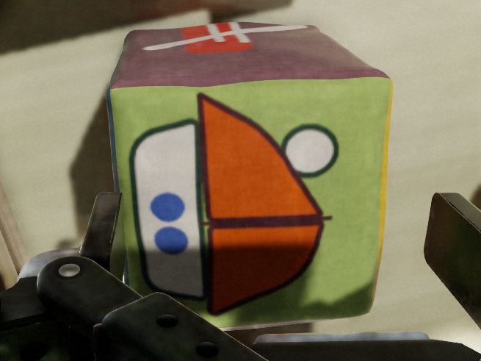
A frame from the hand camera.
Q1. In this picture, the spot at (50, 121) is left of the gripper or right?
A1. left

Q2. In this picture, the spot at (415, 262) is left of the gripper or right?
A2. right

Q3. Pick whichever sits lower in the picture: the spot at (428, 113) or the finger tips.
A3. the finger tips

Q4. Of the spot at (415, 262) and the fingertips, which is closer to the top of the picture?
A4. the fingertips

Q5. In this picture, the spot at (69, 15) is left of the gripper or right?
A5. left

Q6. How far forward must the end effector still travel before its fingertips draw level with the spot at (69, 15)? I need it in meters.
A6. 0.065 meters

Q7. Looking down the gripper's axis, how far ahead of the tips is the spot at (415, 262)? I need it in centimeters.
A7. 7.0 centimeters

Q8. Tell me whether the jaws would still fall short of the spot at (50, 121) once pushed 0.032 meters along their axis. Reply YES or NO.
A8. YES

